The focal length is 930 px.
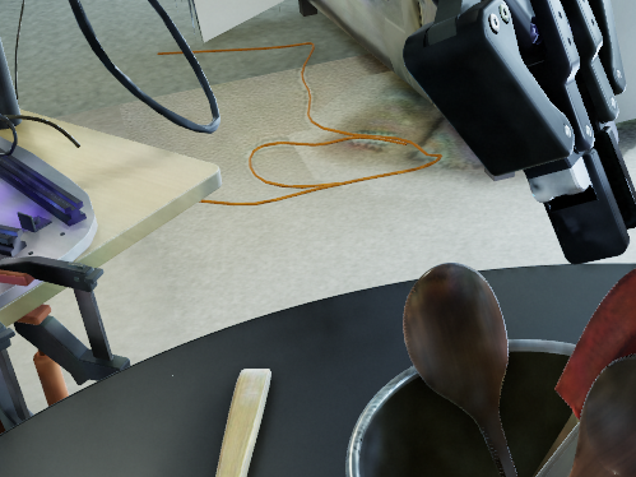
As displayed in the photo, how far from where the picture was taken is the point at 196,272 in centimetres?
218.5

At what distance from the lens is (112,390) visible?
66.6 centimetres

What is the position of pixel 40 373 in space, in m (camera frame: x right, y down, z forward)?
(-0.265, 0.128, 0.881)

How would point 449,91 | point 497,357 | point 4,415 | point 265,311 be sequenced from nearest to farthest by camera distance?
point 449,91 → point 497,357 → point 4,415 → point 265,311

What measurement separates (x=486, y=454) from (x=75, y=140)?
76.4 centimetres

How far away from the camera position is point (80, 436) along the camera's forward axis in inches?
24.75

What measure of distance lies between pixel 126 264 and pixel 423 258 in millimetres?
716

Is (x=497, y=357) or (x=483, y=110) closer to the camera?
(x=483, y=110)

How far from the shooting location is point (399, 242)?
2207mm

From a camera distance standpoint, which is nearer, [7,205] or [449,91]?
[449,91]

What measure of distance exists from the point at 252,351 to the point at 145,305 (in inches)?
56.74

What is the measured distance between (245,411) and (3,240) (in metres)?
0.358

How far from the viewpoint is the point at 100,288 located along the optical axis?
2165 mm

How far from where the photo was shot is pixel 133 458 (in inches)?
23.88

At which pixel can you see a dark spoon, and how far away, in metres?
(440, 342), 0.401 metres

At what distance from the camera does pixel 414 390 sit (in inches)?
16.30

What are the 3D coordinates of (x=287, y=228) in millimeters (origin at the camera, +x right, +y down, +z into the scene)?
(-77, -24, 2313)

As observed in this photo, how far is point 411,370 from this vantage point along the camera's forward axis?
0.409m
